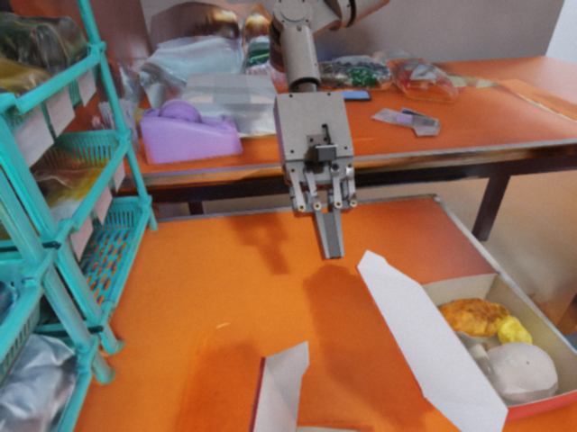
[request] Measure how far the purple tape dispenser at (170, 143) and the spot at (96, 286) are from each other.
[A] 300 mm
[B] 1260 mm
[C] 146 mm
[D] 614 mm
[reply] A
[request] For this image, determine the depth of the purple tape dispenser at (170, 143).
[A] 327 mm
[B] 699 mm
[C] 1494 mm
[D] 153 mm
[reply] B
[request] Distance from camera: which is greater, the spot at (206, 8) or the tall teal plastic rack at (79, 81)?
[A] the spot at (206, 8)
[B] the tall teal plastic rack at (79, 81)
[reply] A
